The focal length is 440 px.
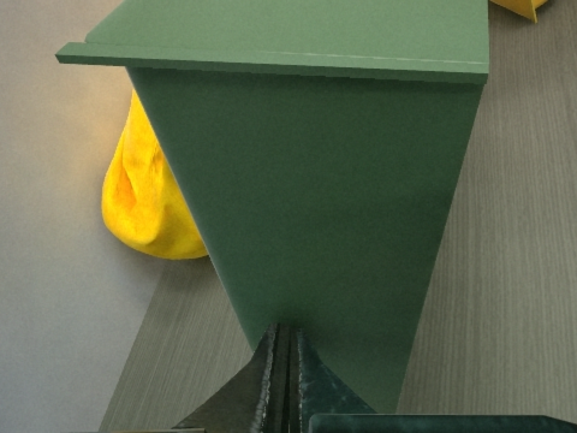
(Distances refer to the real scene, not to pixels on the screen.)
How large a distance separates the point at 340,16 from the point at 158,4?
0.114 ft

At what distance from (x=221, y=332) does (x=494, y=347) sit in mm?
208

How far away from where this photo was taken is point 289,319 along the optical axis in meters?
0.137

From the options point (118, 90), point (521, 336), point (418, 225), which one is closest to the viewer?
point (418, 225)

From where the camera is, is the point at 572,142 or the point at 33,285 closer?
the point at 572,142

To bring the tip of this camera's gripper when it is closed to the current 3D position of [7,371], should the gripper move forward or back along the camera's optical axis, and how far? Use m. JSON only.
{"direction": "forward", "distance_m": 0.196}

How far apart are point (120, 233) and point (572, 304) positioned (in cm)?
30.8

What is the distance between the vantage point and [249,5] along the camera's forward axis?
7.7cm

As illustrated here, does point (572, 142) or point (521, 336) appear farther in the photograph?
point (572, 142)

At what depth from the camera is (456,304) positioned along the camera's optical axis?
0.261 m

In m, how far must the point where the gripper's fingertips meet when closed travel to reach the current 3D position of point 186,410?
0.243

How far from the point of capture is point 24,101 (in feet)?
1.190

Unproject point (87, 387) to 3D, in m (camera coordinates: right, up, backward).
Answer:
(-0.166, -0.142, -0.375)

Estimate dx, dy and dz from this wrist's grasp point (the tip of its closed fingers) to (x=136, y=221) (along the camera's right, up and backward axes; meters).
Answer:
(-0.115, 0.027, -0.206)

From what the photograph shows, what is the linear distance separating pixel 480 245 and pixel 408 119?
0.762 feet

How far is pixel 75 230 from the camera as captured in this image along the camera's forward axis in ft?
1.256

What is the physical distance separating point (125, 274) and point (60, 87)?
17.2 centimetres

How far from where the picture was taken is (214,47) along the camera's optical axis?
6.9 centimetres

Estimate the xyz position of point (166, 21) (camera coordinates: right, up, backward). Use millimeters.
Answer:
(-21, 34, -77)

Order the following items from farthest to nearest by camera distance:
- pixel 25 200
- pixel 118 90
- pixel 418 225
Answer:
1. pixel 118 90
2. pixel 25 200
3. pixel 418 225

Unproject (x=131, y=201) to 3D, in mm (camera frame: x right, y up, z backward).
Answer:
(-121, 12, -350)

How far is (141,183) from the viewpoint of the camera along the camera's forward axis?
0.347 meters

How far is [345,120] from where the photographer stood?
71 millimetres

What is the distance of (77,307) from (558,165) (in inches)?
14.89

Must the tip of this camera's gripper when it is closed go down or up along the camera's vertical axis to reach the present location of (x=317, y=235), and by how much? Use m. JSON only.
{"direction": "up", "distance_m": 0.027}

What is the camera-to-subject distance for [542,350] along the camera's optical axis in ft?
0.728

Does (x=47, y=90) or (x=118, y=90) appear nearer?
(x=47, y=90)
